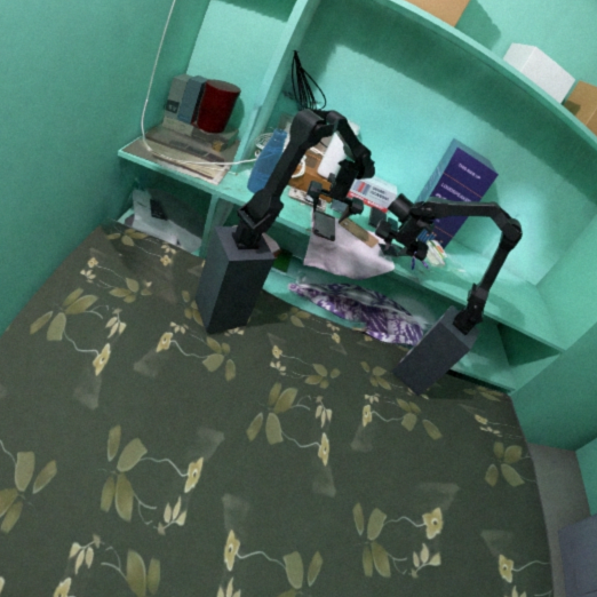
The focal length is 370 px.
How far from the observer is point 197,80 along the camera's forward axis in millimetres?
1185

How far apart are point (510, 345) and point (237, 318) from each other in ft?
4.846

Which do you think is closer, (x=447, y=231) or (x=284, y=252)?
(x=447, y=231)

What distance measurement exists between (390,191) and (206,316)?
2.887ft

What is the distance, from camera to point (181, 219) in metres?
1.440

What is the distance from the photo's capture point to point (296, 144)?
0.818m

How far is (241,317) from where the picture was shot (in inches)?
46.09

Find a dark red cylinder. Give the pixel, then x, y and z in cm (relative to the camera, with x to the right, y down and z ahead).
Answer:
(214, 97), at (-32.2, -73.7, 119.2)

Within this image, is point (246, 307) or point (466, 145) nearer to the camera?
point (246, 307)

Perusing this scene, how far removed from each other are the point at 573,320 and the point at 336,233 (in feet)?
3.916

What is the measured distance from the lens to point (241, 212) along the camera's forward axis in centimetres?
95.2

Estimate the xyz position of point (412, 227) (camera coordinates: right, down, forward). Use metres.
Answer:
(0.340, -0.213, 1.043)

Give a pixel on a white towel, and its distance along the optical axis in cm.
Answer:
(350, 251), 119.9 cm

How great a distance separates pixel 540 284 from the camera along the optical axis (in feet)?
5.447

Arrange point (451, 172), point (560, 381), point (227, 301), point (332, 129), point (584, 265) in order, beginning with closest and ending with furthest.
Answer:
point (332, 129) < point (227, 301) < point (451, 172) < point (584, 265) < point (560, 381)

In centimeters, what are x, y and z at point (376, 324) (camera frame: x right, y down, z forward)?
(31.8, 10.6, 146.5)

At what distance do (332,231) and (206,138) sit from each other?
2.117 feet

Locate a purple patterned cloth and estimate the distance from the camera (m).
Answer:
(347, 305), 1.460 m

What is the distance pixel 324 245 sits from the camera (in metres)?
1.200

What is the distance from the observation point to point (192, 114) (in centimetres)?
127.3
